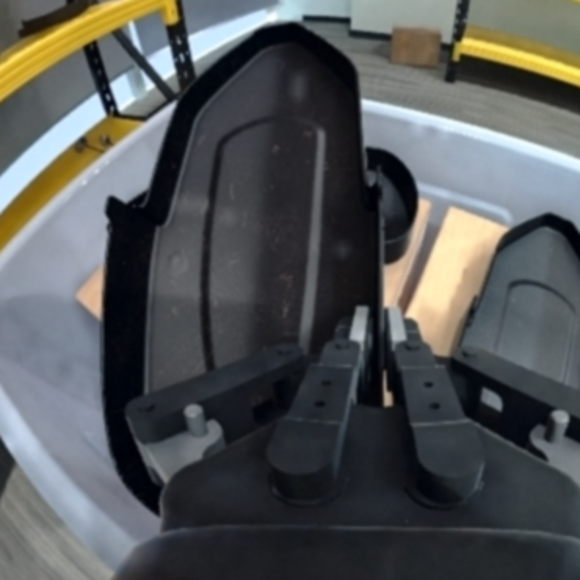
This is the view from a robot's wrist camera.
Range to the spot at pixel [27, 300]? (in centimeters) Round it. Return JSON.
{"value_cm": 29}
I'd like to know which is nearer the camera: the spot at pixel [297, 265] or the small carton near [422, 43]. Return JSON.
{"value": "spot at pixel [297, 265]"}
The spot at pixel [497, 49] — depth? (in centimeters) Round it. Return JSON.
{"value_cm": 113}
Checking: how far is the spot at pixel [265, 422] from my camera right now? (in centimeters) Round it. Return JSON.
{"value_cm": 11}
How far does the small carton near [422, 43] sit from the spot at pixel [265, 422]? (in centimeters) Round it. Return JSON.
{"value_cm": 193}
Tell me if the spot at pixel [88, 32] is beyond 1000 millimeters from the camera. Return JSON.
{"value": false}
